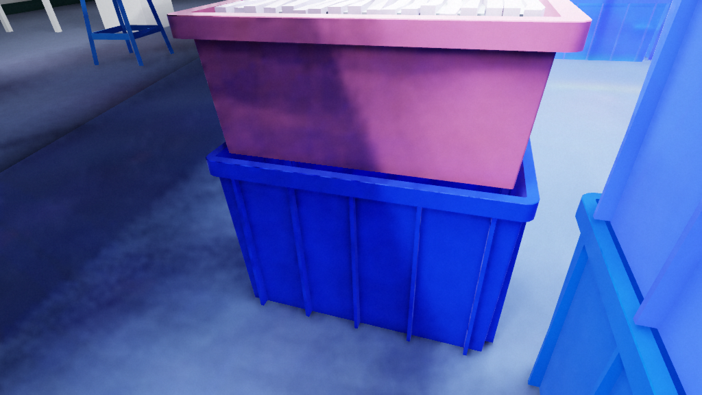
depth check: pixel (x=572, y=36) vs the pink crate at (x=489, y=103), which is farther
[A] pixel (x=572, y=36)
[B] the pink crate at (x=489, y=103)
[B]
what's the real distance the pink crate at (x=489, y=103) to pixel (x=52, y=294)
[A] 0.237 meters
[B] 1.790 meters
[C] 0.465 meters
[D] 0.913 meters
[D]
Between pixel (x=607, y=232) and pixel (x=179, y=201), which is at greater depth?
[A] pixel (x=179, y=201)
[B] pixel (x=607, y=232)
[A]
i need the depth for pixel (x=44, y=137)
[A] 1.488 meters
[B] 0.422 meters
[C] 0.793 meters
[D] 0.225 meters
[A]
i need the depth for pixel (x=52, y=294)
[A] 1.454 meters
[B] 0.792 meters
[B]
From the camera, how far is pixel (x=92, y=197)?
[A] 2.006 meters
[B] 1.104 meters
[B]
